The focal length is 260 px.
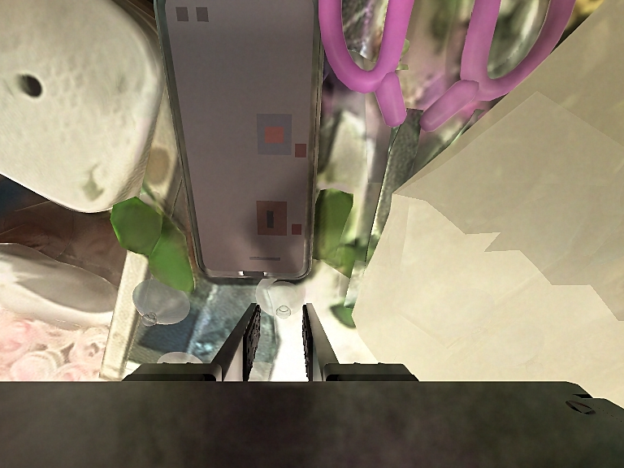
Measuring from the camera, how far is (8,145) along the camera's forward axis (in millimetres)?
295

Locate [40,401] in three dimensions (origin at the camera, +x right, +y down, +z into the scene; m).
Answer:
(-0.065, 0.040, 0.055)

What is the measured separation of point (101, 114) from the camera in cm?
29.1

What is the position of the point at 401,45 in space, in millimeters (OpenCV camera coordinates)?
(38, -82, 115)

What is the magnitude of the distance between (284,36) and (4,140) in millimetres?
425

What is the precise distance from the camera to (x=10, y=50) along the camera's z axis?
0.851ft

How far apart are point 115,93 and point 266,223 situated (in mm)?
294

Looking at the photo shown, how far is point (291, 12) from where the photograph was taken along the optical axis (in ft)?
0.36

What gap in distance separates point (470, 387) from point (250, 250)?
0.12 m

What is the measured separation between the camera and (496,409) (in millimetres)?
62

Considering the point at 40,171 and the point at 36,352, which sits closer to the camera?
the point at 40,171

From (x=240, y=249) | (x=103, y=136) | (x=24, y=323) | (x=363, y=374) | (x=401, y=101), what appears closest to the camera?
(x=363, y=374)

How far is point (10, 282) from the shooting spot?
0.32 metres

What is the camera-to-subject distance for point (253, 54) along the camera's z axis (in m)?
0.12

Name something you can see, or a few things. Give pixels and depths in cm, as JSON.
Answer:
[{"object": "purple handled scissors", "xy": [400, 18], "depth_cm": 11.0}, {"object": "clear suction cup", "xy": [283, 298], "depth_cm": 17.6}, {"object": "phone", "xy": [262, 227], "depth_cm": 15.4}, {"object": "leaf", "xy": [140, 219], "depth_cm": 14.7}]

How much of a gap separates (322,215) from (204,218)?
71 mm

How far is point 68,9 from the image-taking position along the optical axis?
0.823 ft

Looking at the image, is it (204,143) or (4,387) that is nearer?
(4,387)
